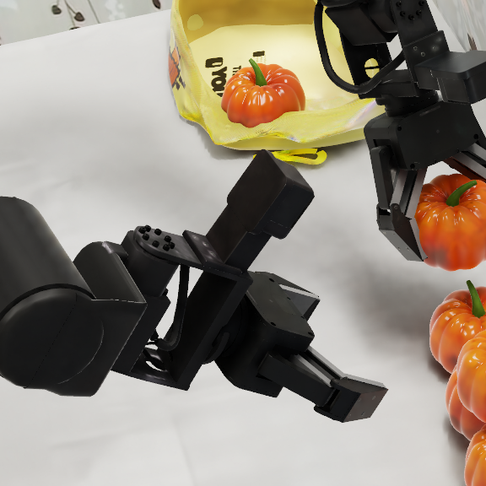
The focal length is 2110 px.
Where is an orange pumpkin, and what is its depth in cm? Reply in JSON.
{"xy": [472, 227], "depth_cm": 177.4}
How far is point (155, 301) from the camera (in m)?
1.418
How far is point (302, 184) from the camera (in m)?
1.422
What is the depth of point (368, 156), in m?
2.125
